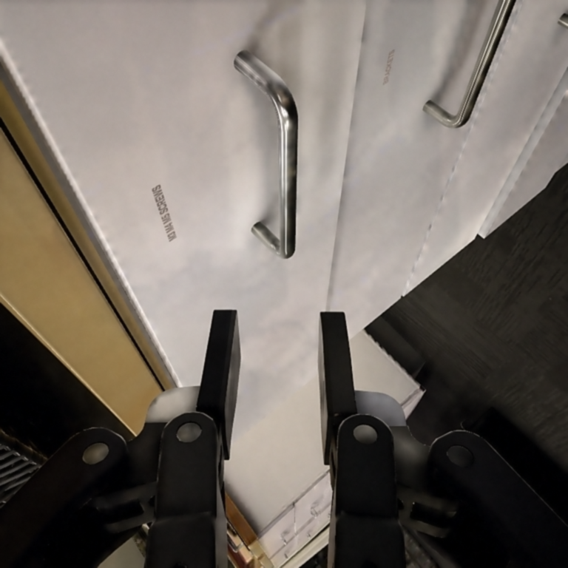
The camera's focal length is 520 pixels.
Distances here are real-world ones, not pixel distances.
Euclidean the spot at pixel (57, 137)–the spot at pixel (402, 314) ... 1719mm
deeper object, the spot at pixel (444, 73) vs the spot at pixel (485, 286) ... the spot at pixel (485, 286)
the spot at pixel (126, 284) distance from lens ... 240mm
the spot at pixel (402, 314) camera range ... 1802mm
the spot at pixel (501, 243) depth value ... 1218mm
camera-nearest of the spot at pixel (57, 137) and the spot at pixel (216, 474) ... the spot at pixel (216, 474)
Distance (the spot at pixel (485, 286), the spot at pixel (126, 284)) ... 1267mm
